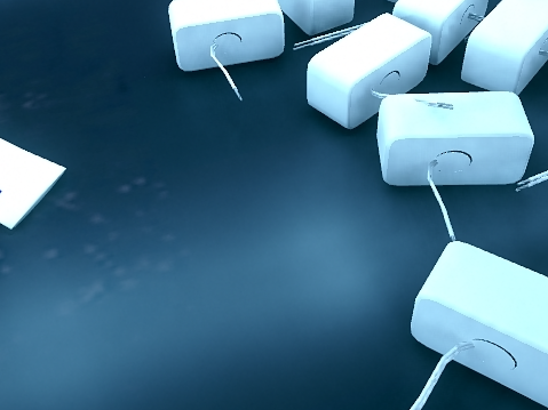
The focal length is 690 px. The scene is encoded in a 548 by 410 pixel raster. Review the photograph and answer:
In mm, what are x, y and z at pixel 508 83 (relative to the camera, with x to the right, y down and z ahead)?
(73, -38, 221)

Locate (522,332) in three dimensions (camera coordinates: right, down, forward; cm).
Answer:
(5.0, 2.6, 14.8)

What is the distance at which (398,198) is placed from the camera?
0.201m

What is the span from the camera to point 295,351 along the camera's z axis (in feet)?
0.556

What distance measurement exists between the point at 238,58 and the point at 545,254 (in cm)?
11.9

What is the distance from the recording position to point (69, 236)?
0.639ft

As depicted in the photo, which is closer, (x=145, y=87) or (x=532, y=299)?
(x=532, y=299)

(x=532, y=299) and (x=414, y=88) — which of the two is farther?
(x=414, y=88)

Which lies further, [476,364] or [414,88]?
[414,88]

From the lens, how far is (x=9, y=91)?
0.241 meters

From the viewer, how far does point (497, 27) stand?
21.9cm

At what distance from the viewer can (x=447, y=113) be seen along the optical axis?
0.193 meters

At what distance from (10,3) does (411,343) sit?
217 millimetres

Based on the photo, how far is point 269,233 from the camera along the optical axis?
0.194 m

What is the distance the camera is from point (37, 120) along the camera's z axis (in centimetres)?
22.9

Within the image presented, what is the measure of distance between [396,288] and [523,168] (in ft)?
0.169

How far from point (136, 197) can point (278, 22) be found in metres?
0.080
